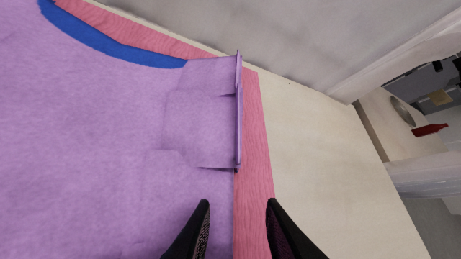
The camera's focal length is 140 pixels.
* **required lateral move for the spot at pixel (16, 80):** left
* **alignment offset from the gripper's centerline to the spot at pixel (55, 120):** 5.6 inches to the left, then 2.3 inches up
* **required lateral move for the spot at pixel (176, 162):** left
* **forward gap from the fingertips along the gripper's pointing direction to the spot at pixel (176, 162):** 1.3 inches
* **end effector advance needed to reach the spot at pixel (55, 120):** 1.1 inches
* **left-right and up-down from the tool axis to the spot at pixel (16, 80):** 6.7 inches to the left, then 3.5 inches up
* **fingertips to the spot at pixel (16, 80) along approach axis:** 1.4 inches
